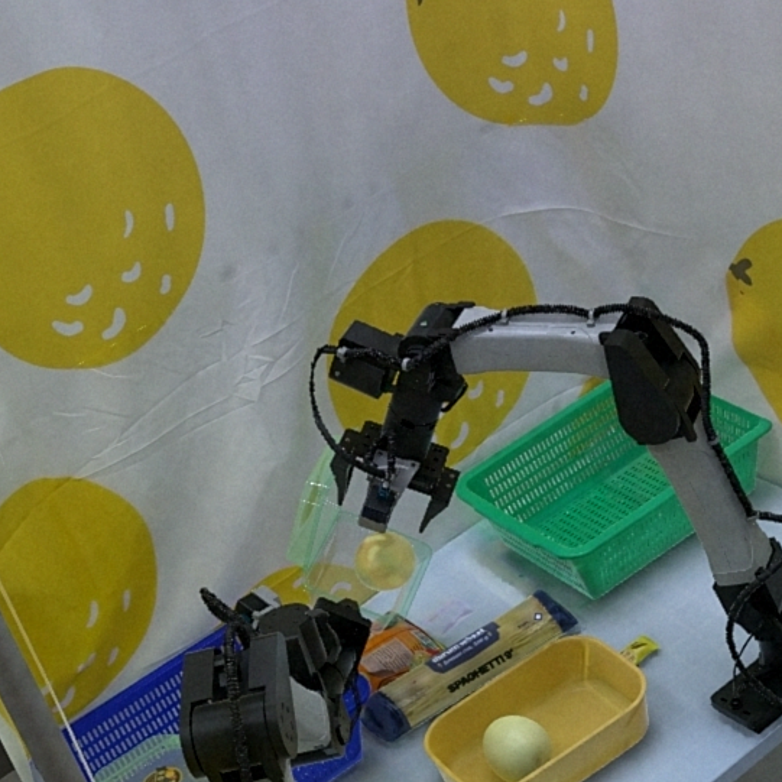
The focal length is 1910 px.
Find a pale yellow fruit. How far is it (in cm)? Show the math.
Position in the image: (379, 565)
Endpoints: (354, 561), (414, 561)
Size in the image = 414 - 354 = 60 px
Real size ≈ 7.2 cm
Depth = focal length * real size / size in the image = 1910 * 7.2 / 60 = 229.2 cm
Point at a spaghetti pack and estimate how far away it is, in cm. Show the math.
Position in the image: (402, 704)
Endpoints: (366, 728), (560, 605)
Size in the image = sqrt((560 - 366)^2 + (728 - 605)^2) = 230 px
Real size ≈ 27.5 cm
Depth = focal length * real size / size in the image = 1910 * 27.5 / 230 = 228.4 cm
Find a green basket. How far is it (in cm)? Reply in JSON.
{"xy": [577, 565], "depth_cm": 229.3}
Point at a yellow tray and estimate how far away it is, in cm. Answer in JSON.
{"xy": [558, 687], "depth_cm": 220.8}
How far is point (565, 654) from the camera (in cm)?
219.9
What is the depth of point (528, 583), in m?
2.412
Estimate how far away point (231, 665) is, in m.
1.641
